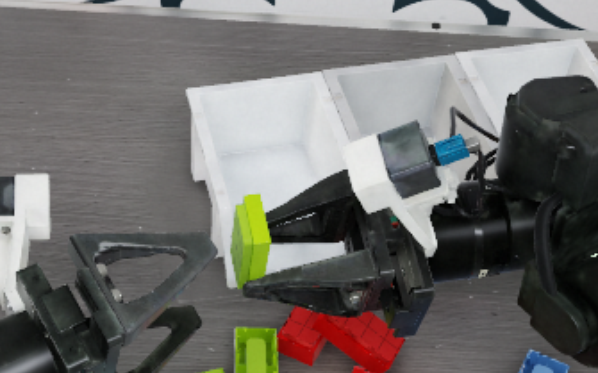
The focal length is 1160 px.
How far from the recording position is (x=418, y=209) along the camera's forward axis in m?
0.660

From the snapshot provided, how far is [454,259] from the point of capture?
0.686 m

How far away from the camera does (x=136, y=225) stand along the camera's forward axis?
3.250 ft

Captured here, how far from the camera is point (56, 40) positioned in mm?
1150

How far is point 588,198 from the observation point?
25.77 inches

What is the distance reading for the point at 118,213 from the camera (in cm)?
99.9

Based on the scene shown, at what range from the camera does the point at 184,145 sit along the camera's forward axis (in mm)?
1061

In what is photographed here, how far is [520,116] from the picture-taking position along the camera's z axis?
2.176 feet

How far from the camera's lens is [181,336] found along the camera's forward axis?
0.691 m
